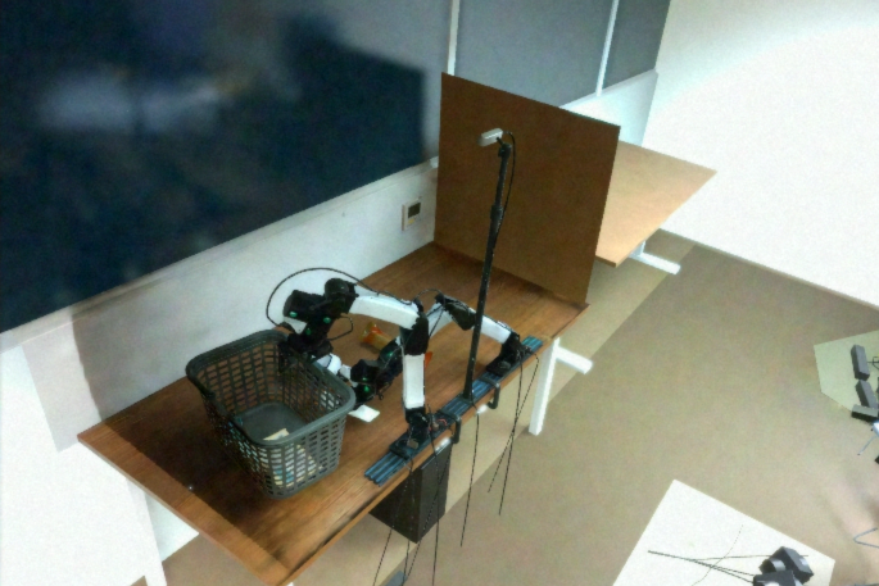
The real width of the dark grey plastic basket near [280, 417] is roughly 0.5 m.
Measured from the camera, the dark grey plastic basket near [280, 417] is 2.1 m away.
